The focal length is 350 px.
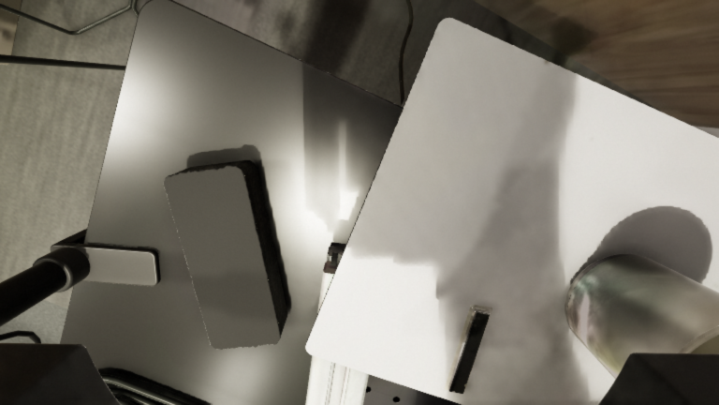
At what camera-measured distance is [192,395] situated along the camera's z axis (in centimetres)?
30.1

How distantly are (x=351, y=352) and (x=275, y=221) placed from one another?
10.3 centimetres

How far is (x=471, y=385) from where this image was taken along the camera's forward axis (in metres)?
0.22

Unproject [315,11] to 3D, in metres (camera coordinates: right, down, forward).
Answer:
(-0.122, -0.535, 0.997)

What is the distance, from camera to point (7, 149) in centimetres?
111.4

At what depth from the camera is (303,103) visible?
0.764 feet

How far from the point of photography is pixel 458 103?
7.05 inches

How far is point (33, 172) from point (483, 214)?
1461mm

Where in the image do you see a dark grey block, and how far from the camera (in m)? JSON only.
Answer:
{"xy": [214, 198], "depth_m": 0.221}

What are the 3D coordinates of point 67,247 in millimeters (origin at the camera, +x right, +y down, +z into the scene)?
(-209, 33, 255)

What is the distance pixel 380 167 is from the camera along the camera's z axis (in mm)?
187

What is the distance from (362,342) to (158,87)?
20.8cm

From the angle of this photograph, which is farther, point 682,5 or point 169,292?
point 682,5

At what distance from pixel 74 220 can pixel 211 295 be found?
50.04 inches

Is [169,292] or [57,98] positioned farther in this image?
[57,98]

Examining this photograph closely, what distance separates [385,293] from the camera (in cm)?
20.5

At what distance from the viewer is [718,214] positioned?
7.69 inches

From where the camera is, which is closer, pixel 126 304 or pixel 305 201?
pixel 305 201
